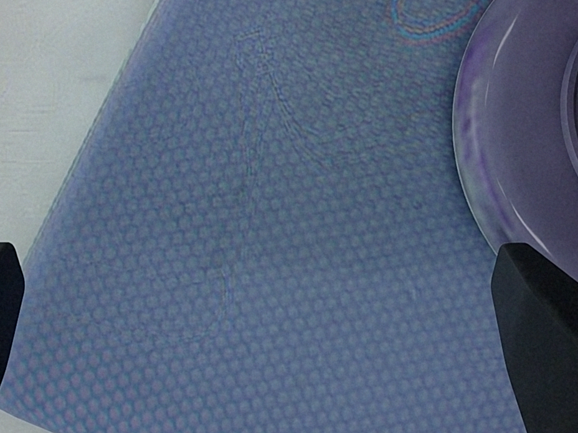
Q: From the camera, how far is the point at (339, 260)?
A: 262mm
Q: What distance separates the point at (114, 290) from the camera?
A: 260mm
Q: If I'm looking through this camera, how far away is the point at (465, 99)?
A: 264mm
Q: How far into the scene is the point at (445, 14), counting from the camera?
A: 279mm
Q: How much distance separates the camera from the point at (423, 401)?
A: 258mm
Q: Looking at this photo, what's the depth of the point at (34, 370)?
A: 257mm
Q: How far off is the point at (317, 266) from whoever took this picture?
A: 261mm
